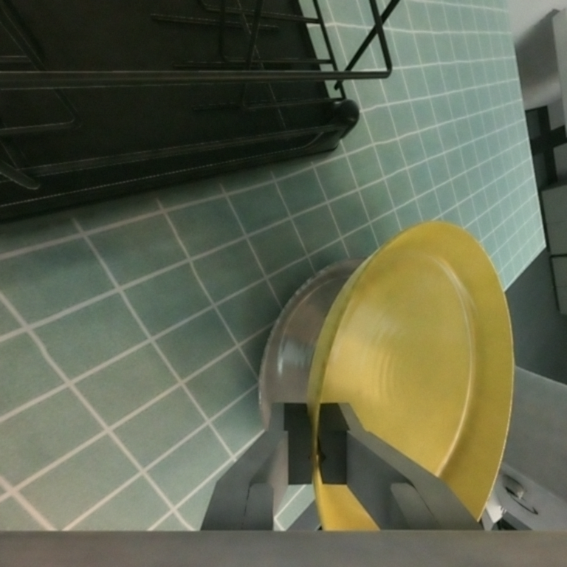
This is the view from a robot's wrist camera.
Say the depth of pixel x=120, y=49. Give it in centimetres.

11.5 centimetres

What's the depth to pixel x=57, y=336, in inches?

4.4 inches

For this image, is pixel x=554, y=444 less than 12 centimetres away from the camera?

no

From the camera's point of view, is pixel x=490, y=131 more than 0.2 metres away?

yes

